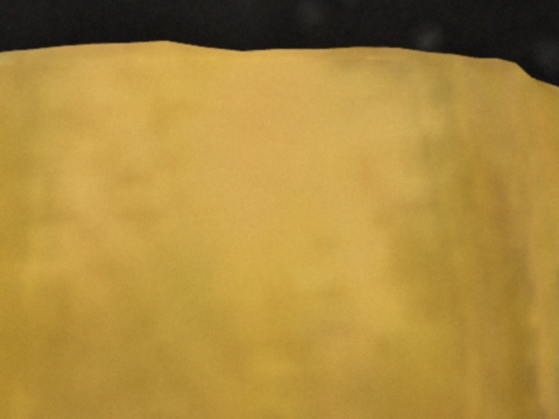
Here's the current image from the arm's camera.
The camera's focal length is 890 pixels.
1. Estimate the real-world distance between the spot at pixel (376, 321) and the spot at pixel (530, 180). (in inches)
0.6 in.
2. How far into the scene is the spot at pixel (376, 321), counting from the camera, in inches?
2.1 in.
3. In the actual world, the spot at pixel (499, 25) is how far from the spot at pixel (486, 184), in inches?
2.1 in.
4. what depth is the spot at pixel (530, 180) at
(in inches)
2.3 in.
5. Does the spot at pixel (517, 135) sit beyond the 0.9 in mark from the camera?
Yes.
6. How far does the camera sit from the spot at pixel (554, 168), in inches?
2.5 in.
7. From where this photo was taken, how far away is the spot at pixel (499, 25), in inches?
4.1 in.
